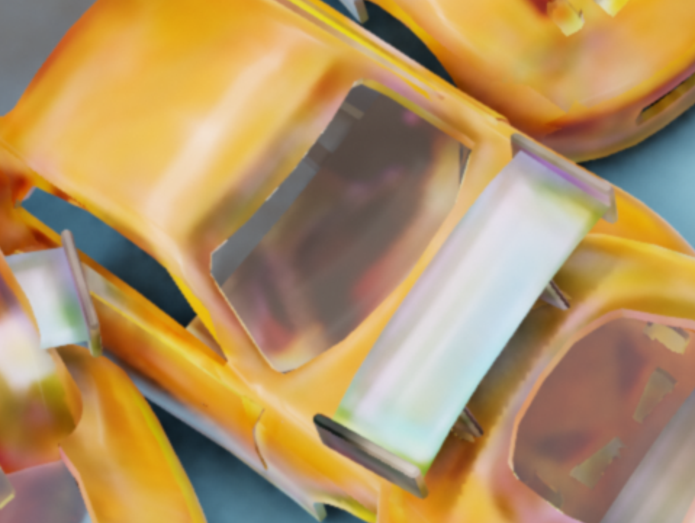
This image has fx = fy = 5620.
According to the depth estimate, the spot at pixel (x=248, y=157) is 675 millimetres from the camera.
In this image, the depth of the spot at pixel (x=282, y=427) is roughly 672 millimetres.
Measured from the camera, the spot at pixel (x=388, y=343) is 636 millimetres away.
